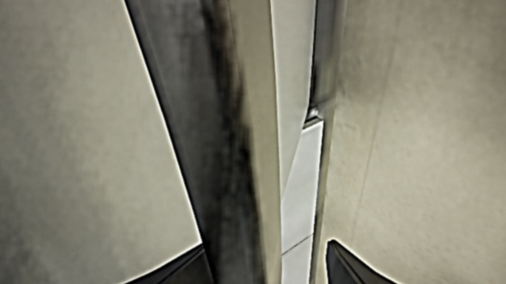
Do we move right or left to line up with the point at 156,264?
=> left
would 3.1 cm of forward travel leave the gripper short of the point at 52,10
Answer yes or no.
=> no
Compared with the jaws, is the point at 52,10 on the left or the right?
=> left
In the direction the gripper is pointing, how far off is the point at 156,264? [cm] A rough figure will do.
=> 2 cm
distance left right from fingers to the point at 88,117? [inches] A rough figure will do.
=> left 2 in
